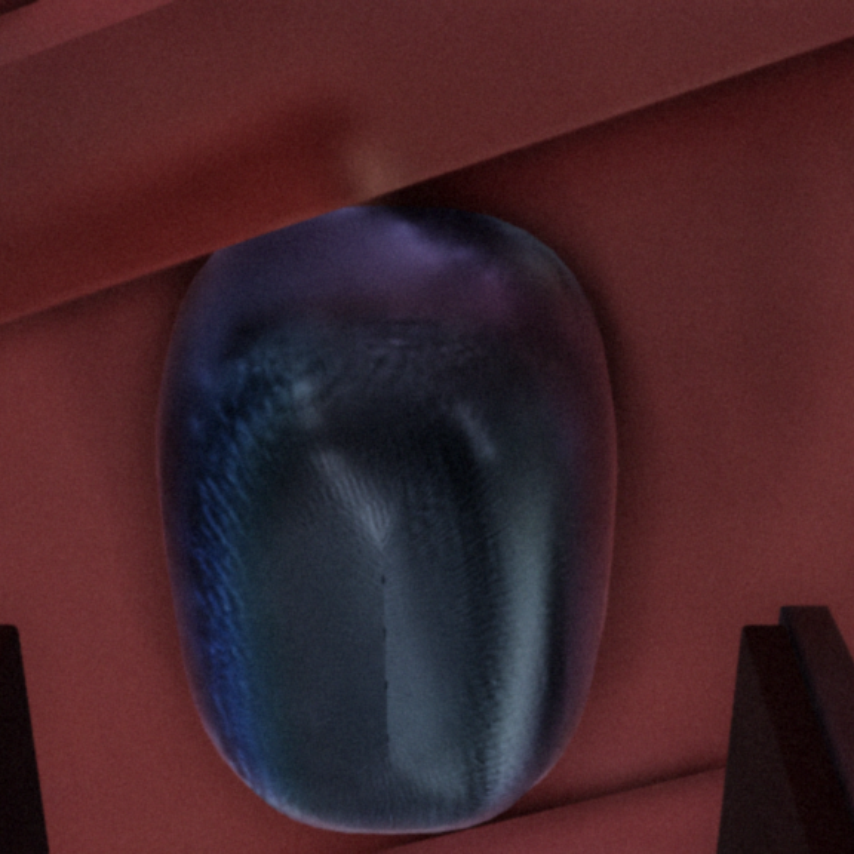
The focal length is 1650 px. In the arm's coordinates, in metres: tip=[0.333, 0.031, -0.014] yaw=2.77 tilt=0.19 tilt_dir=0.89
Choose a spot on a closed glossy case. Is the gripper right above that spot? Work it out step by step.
Closed glossy case: pixel (466, 457)
Where the gripper would land: (393, 624)
Error right in the image ≈ 0.005 m
Error up in the image ≈ 0.017 m
Image right, in the arm's axes = (cos(yaw), sin(yaw)) = (cos(2.77), sin(2.77)) = (-0.932, 0.363)
Image up, in the arm's axes = (-sin(yaw), cos(yaw)) = (-0.363, -0.932)
Move = error right × image right + error up × image up = 0.005 × (-0.932, 0.363) + 0.017 × (-0.363, -0.932) = (-0.011, -0.014) m
New position = tip + move = (0.333, 0.031) + (-0.011, -0.014) = (0.322, 0.017) m
Distance to move = √((-0.011)² + (-0.014)²) = 0.018 m
Lined up (within 0.02 m)? 0.018 < 0.02, so yes
